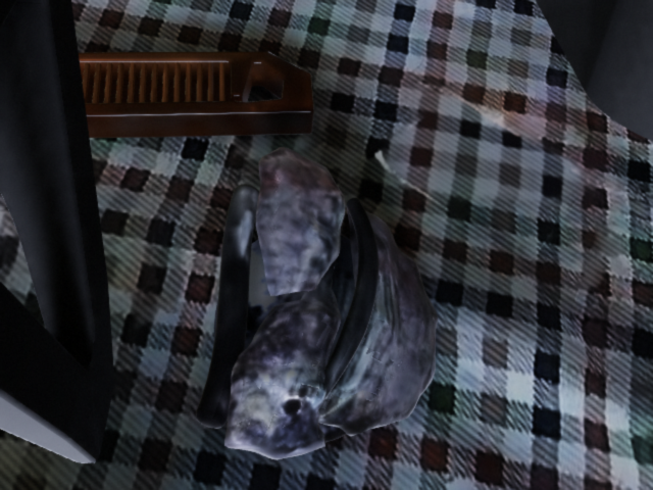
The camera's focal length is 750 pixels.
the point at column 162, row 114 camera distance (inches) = 8
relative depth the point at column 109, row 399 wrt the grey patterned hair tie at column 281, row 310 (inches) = -2
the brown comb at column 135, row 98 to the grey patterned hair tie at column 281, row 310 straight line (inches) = 3
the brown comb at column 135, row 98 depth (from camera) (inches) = 8
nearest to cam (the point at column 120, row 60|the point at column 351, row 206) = point at column 351, row 206
